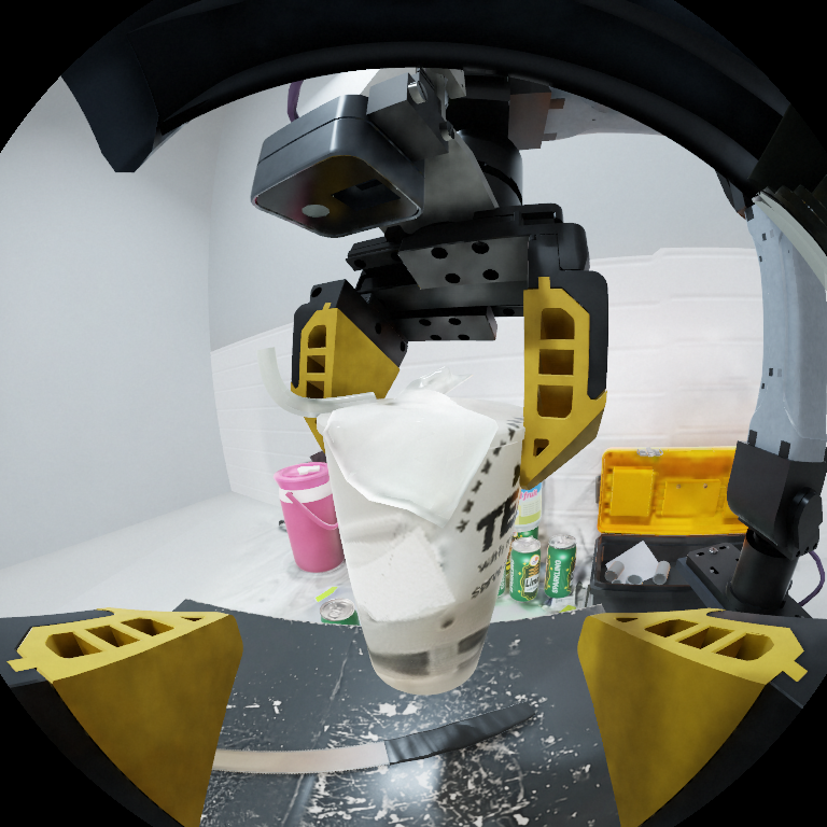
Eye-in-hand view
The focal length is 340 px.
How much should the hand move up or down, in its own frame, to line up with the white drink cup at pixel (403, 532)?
up: 2.3 cm
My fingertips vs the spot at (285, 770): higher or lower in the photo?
higher
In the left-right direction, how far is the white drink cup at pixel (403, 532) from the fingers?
left: 0.2 cm
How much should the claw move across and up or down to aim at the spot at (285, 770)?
left: 8.0 cm / down: 16.9 cm
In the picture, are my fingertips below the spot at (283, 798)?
no
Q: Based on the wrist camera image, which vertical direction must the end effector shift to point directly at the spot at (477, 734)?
down
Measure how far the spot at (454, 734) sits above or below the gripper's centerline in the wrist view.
down: 15.3 cm
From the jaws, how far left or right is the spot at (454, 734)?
right: 2.8 cm
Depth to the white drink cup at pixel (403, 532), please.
9.6 cm
